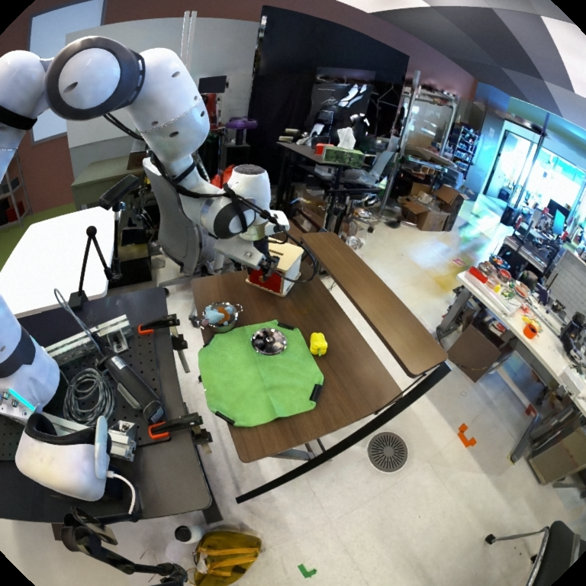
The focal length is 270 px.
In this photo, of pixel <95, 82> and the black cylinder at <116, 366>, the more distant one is the black cylinder at <116, 366>.
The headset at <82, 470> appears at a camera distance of 8.9 in.
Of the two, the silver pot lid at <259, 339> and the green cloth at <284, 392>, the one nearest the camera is the green cloth.
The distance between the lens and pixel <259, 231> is 24.7 in.
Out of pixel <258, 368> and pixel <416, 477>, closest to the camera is pixel <258, 368>.
